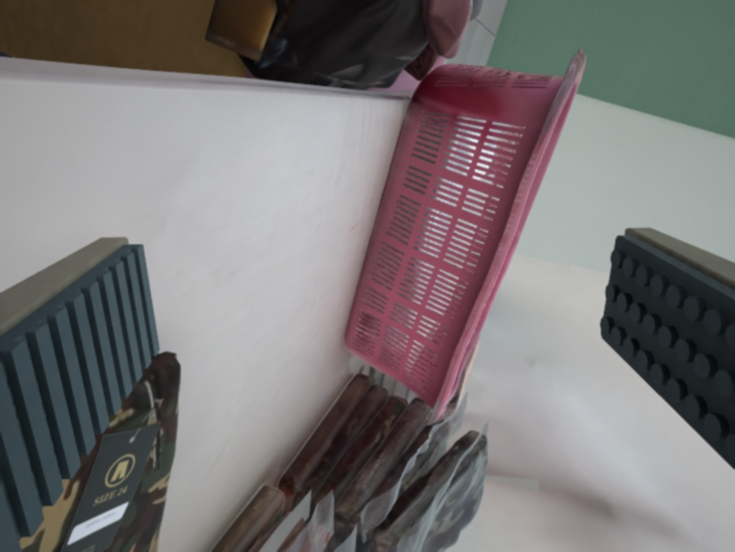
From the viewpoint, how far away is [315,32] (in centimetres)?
45.8

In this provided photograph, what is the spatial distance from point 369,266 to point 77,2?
0.476 metres

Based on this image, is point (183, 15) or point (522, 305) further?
point (522, 305)

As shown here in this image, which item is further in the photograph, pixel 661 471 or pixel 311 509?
pixel 661 471

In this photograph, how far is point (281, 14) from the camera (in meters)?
0.446

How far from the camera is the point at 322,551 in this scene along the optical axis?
659mm

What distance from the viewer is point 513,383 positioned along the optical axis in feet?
4.380

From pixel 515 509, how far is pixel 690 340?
1026mm

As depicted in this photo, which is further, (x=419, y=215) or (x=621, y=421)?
(x=621, y=421)

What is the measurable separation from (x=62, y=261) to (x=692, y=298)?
3.32 inches

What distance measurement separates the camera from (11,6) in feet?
2.342

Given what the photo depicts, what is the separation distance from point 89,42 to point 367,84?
1.118ft

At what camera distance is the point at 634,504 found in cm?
94.1

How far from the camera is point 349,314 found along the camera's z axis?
0.752 metres

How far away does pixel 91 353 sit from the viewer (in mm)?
67

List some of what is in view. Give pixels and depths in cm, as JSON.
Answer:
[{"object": "camouflage packet", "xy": [455, 497], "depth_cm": 82.7}, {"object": "pink plastic basket", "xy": [450, 97], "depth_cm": 61.8}]

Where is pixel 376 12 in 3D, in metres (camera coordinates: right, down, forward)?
(0.008, -0.217, 0.439)

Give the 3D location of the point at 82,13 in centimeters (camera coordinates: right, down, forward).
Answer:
(-33.9, -31.2, 63.2)
